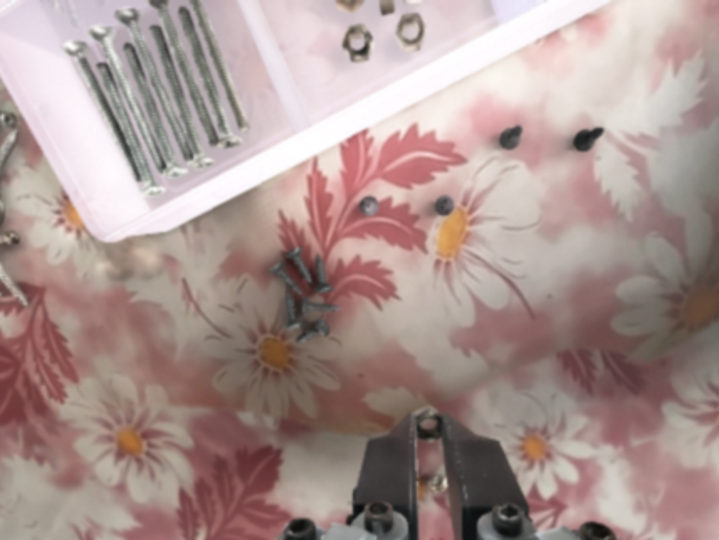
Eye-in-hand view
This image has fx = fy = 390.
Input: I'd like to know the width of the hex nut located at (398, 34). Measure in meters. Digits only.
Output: 0.012
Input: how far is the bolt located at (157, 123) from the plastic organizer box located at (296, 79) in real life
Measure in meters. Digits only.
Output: 0.057
